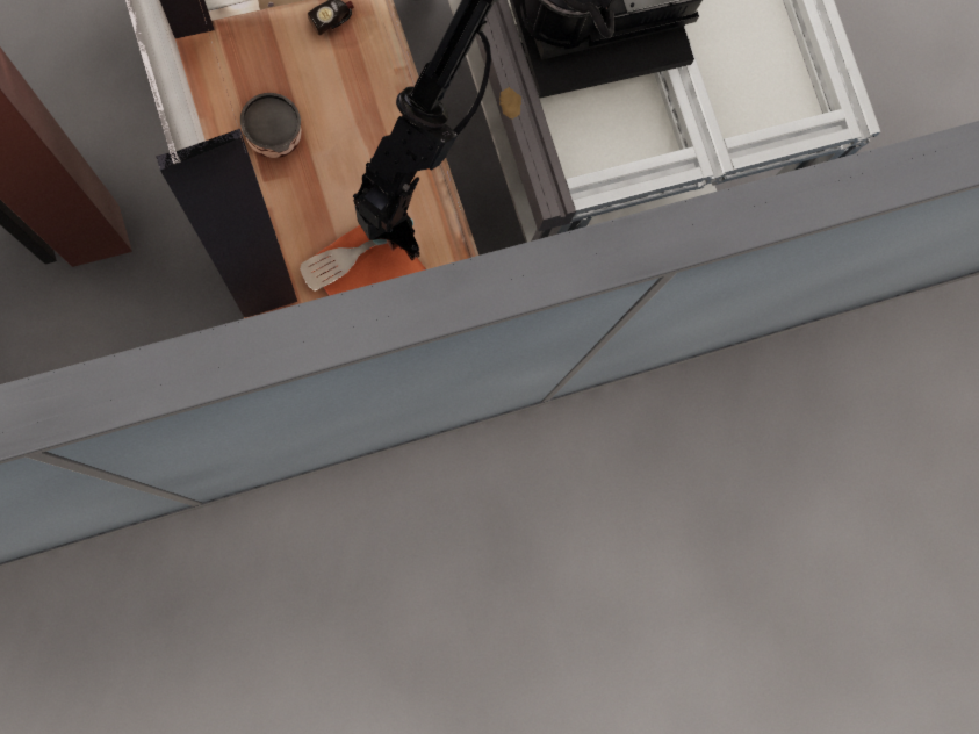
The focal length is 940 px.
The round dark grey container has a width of 6.6 centimeters.
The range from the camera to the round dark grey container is 107.0 centimeters.
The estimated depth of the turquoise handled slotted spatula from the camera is 105.8 centimeters.
